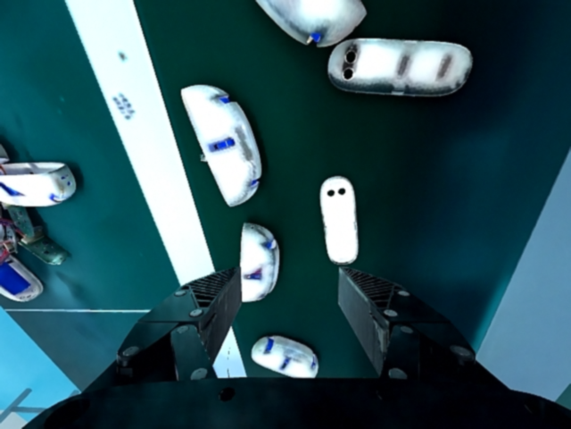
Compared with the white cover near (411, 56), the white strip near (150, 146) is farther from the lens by 5.0 centimeters.
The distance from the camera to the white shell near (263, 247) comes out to 20.6 centimeters.
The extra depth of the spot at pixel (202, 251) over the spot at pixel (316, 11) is 12.1 centimeters.
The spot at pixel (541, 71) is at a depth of 15.2 centimeters.
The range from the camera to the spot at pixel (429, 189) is 19.5 centimeters.
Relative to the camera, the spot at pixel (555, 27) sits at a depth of 14.1 centimeters.
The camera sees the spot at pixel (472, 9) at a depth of 14.1 centimeters.
